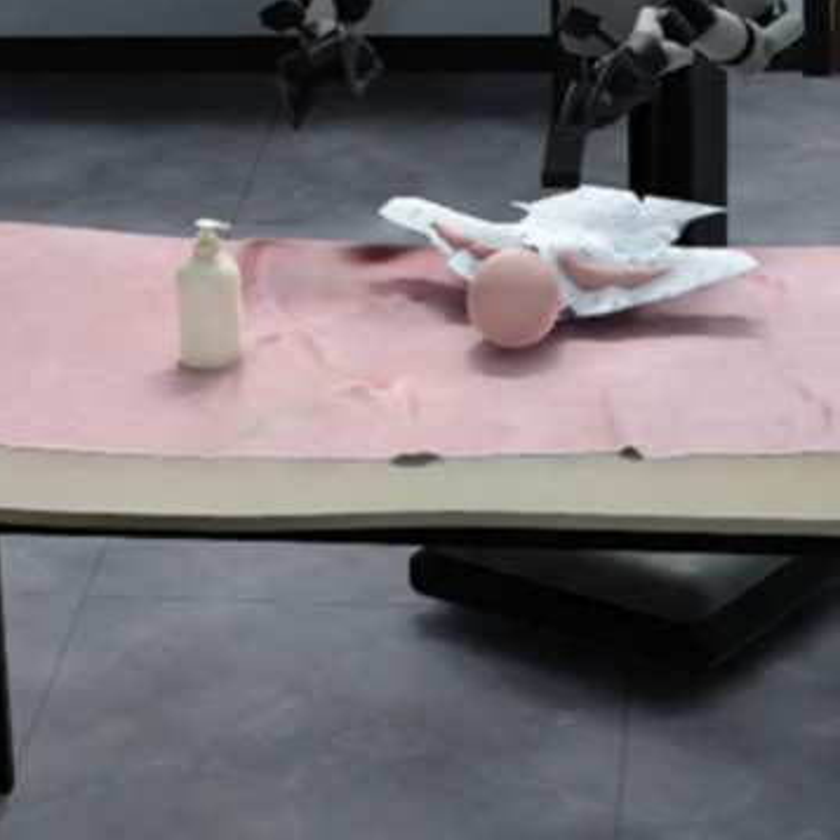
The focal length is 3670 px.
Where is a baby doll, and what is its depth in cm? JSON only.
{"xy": [556, 236], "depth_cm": 436.3}
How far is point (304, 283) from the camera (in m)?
4.535
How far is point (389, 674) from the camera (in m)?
5.137
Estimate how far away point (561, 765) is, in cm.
485.6
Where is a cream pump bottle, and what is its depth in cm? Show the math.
Pixel: (198, 276)
Endpoints: (205, 259), (212, 369)
Apparent span = sqrt((212 - 205)^2 + (369 - 259)^2) = 110 px
Real span ≈ 13.2 cm
Distance = focal length * real span / apparent span = 3670 * 13.2 / 110 = 440.4 cm
